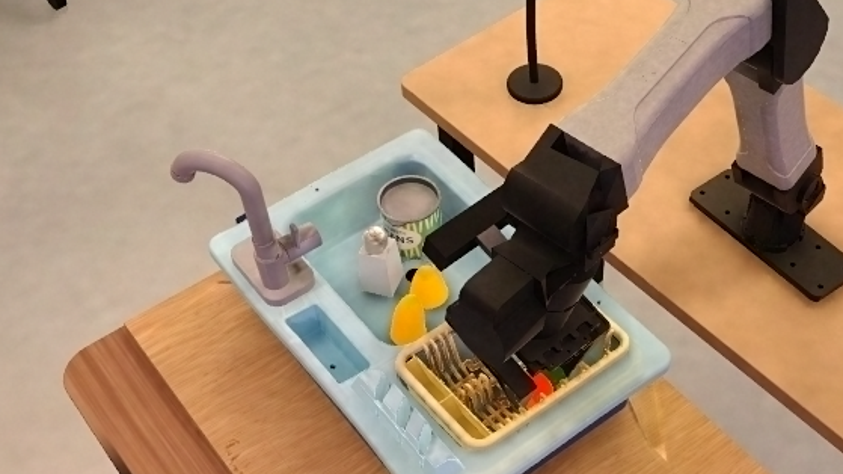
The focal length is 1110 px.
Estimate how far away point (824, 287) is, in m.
1.193
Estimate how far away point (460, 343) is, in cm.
104.4
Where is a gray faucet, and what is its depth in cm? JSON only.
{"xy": [309, 240], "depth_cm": 103.9}
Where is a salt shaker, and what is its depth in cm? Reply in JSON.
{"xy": [380, 260], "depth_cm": 108.5}
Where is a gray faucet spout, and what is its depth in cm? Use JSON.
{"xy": [239, 174], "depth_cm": 94.6}
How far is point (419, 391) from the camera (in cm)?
97.9
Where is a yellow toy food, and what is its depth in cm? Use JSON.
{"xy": [429, 275], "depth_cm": 109.2}
